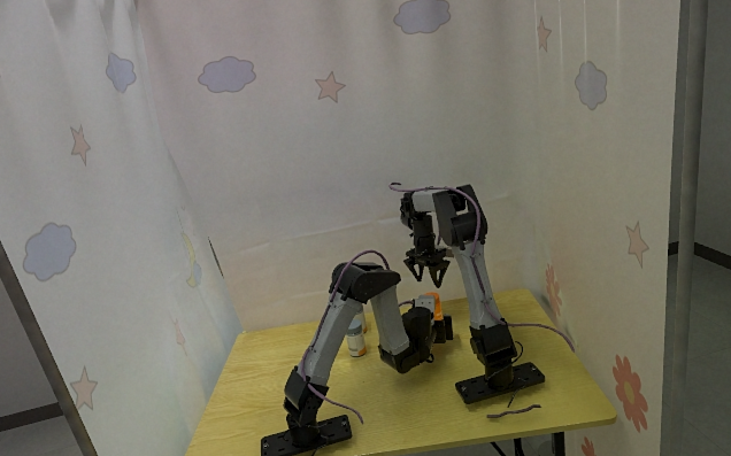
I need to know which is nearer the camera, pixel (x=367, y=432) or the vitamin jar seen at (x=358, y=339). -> Pixel (x=367, y=432), I think.
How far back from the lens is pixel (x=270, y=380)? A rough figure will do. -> Pixel (x=270, y=380) sits about 135 centimetres away.
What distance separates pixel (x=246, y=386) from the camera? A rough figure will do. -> It's about 135 centimetres away.
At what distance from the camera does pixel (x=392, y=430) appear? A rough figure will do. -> I'd estimate 110 centimetres.
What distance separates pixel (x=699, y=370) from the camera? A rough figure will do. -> It's roughly 214 centimetres from the lens.
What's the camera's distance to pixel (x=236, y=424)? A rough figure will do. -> About 121 centimetres.
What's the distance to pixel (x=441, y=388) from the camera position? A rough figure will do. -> 120 centimetres.
